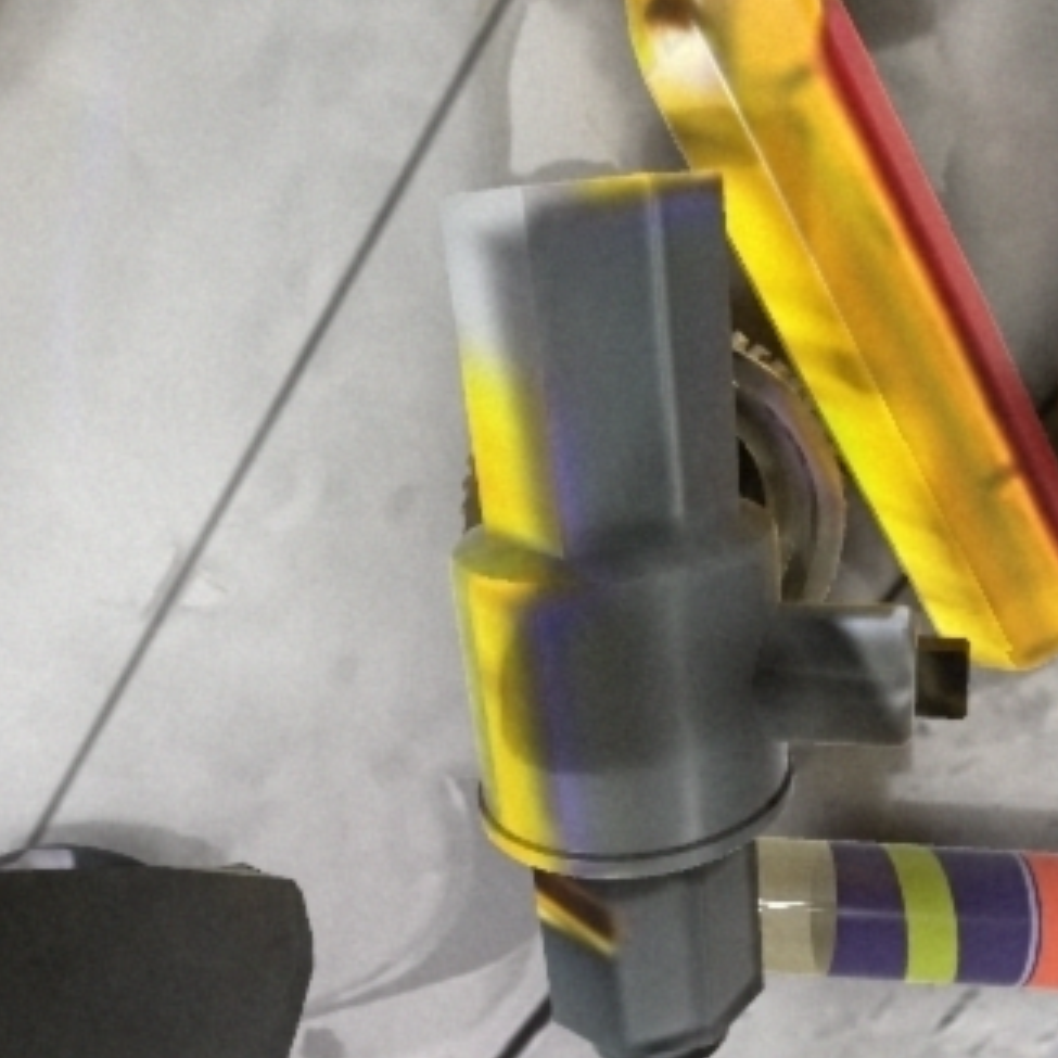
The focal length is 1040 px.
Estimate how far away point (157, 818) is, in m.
0.187
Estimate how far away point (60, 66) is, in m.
0.142
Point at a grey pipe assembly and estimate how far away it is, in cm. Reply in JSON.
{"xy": [597, 776], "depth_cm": 11.6}
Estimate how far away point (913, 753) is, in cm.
18.0
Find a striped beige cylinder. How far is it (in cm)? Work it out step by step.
Position in the image: (900, 887)
Endpoints: (968, 986), (975, 850)
Size in the image = √((975 - 968)² + (986 - 850)²) = 136 px
Physical size ≈ 2.2 cm
Depth = focal length × physical size / size in the image = 1040 × 2.2 / 136 = 16.8 cm
